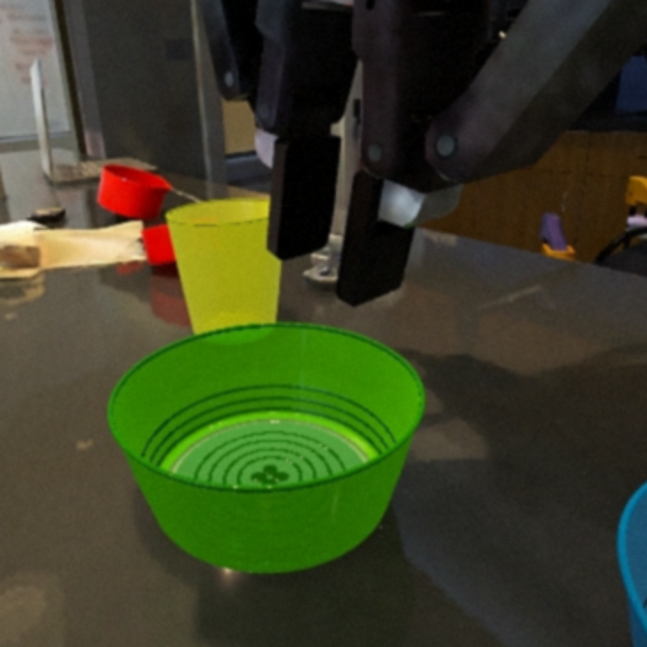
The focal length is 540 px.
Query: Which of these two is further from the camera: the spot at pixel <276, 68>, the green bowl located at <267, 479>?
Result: That would be the green bowl located at <267, 479>.
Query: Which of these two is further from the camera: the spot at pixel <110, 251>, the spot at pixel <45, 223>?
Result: That would be the spot at pixel <45, 223>.
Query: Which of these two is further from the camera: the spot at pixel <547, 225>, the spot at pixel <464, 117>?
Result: That would be the spot at pixel <547, 225>.
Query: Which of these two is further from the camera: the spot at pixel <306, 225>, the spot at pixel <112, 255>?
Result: That would be the spot at pixel <112, 255>.
